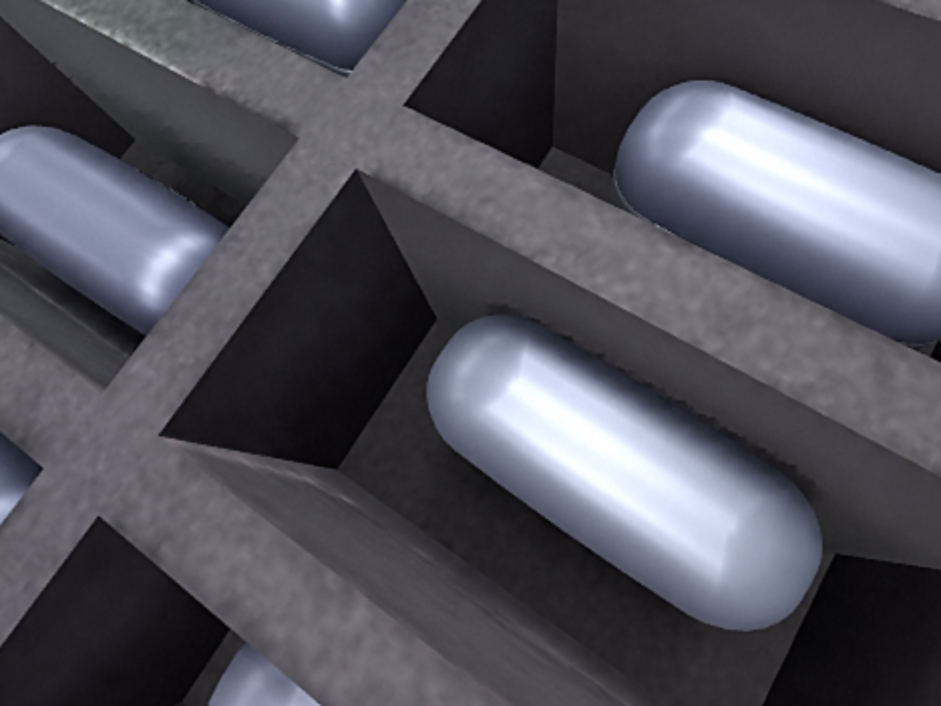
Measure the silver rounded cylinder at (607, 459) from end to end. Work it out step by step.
True span: about 5.4 cm
Edges: (444, 350), (805, 591)
Span in the image = sqrt((805 - 444)^2 + (591 - 350)^2) = 434 px
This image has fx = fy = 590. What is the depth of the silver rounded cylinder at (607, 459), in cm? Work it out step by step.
Distance from the camera = focal length * true span / span in the image = 590 * 5.4 / 434 = 7.3 cm
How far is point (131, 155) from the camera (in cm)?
15.7
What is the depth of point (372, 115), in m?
0.076
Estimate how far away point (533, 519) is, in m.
0.118
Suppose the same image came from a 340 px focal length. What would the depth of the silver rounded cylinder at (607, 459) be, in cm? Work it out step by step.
Distance from the camera = focal length * true span / span in the image = 340 * 5.4 / 434 = 4.2 cm
